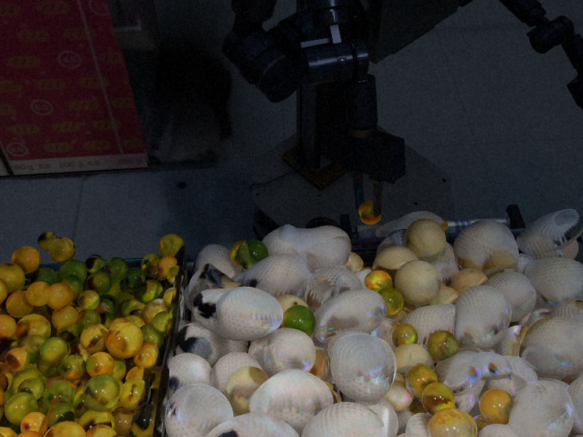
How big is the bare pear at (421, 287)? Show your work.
Actual size ≈ 8.3 cm
Edges: (405, 262), (431, 301)
Size in pixels = sqrt((431 - 405)^2 + (301 - 262)^2) = 47 px
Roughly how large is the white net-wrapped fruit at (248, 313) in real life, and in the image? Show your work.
Actual size ≈ 11.1 cm
Edges: (216, 313), (283, 313)
Size in pixels = 283 - 216 = 67 px
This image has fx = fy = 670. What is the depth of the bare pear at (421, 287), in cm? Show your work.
Depth = focal length * actual size / size in pixels = 670 * 8.3 / 47 = 118.3 cm
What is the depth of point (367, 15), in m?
1.36
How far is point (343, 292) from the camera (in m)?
1.15
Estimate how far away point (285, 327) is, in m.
1.10
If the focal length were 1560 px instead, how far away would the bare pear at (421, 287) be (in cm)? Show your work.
Depth = focal length * actual size / size in pixels = 1560 * 8.3 / 47 = 275.5 cm
